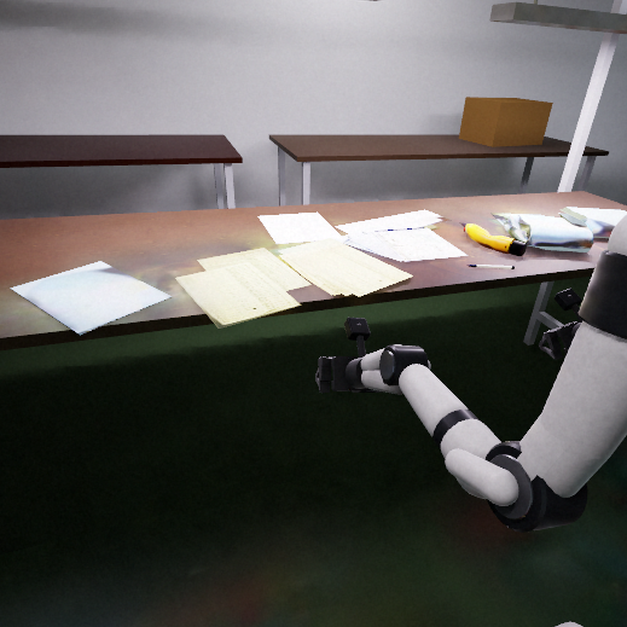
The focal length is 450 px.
Input: How far is it from the white printed sheet at [424, 248] over to the pale blue paper at [92, 301]? I need it in centimeters. No need to be exact.
Output: 90 cm
Input: Please estimate how far the point at [370, 416] lies from the cream form sheet at [364, 270]. I need it in centimeters. No need to be exact.
Output: 92 cm
Input: Find the depth of the white printed sheet at [424, 248]. I need it in centimeters. No need to be exact.
Output: 134 cm
Input: Estimate how far from the lens the point at [170, 460] is. I need it in centimeters. No need to be exact.
Output: 169 cm
Input: Let me know the depth of the cream form sheet at [364, 270]. I need it in centimeters. No need to be exact.
Output: 118 cm
